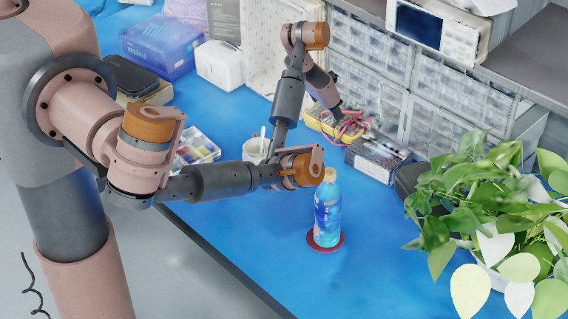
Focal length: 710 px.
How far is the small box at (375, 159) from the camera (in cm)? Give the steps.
True size ≈ 11.1 cm
Edges: (367, 175), (387, 138)
Apparent size = √((387 − 367)² + (175 − 138)²) = 42 px
Depth = focal length × true size ÷ apparent size = 710 × 11.1 ÷ 42 = 187.6 cm
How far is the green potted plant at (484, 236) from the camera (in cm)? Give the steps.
True size ≈ 35.3 cm
Edges: (484, 130), (484, 303)
Apparent size = 303 − 130 = 173 px
Depth = focal length × true size ÷ apparent size = 710 × 35.3 ÷ 173 = 144.9 cm
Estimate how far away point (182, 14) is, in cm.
215.0
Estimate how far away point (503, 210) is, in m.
1.36
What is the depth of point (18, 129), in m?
1.18
